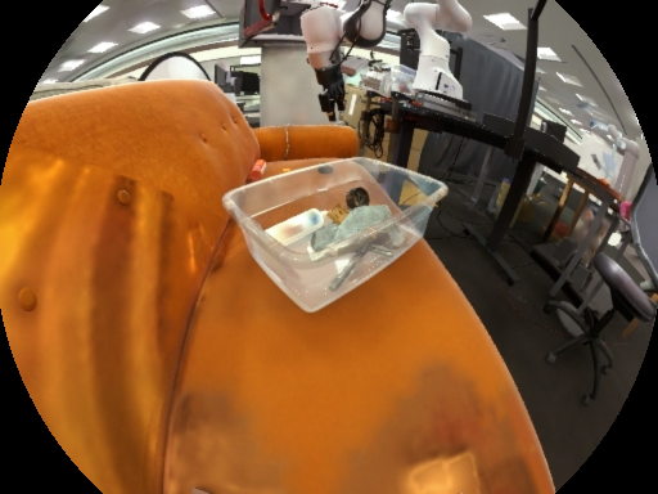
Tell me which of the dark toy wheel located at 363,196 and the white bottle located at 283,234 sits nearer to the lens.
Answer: white bottle
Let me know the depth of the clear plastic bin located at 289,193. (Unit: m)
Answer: 0.484
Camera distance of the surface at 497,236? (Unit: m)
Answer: 1.135
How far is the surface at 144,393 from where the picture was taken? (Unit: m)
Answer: 0.170
